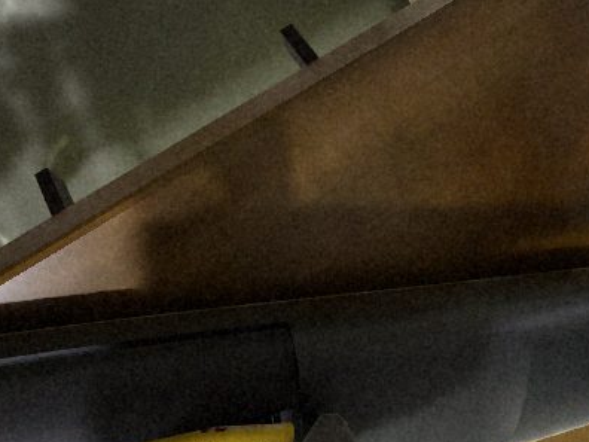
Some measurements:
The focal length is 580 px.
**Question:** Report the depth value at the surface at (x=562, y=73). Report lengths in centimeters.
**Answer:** The surface at (x=562, y=73) sits about 13.0 centimeters away.

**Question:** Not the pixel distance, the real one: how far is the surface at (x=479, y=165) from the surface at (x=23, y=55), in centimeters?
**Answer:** It's about 79.0 centimeters.

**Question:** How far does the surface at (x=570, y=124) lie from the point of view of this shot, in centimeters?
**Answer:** That's 13.6 centimeters.

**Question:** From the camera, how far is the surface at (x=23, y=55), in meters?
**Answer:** 0.794 meters.

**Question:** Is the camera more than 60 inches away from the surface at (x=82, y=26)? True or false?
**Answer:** false

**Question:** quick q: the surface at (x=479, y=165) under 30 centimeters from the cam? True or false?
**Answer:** true

